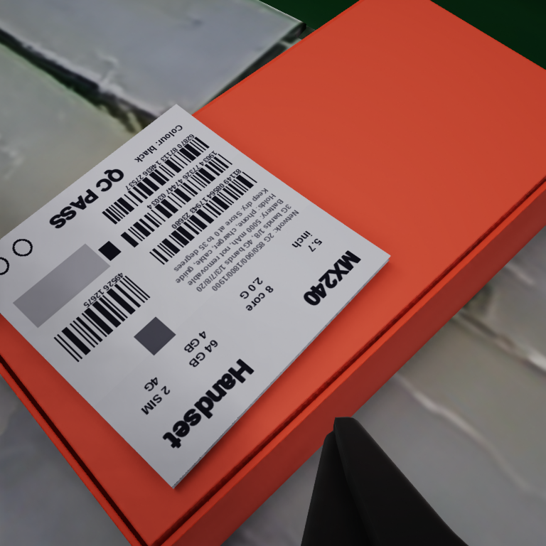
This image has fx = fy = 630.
What is the distance between the camera and the spot at pixel (229, 511) (centimeters)? 15.4
Which is nearer to us in this shot, the white label at pixel (193, 246) or the spot at pixel (320, 94)? white label at pixel (193, 246)
Give the depth of the red box at pixel (505, 242) relative to the camera. [centimeters] 18.7
When you look at this photo, can you tell me which of the two, the spot at pixel (488, 21) or the spot at pixel (116, 431), is positioned farther away from the camera that took it? spot at pixel (488, 21)
the spot at pixel (517, 227) vs the spot at pixel (136, 306), which is further away spot at pixel (517, 227)
how far is it the white label at pixel (193, 246) to the red box at pixel (505, 242)
[centimeters] 9.2
Camera distance of the spot at pixel (224, 205) (centimeters)? 17.0
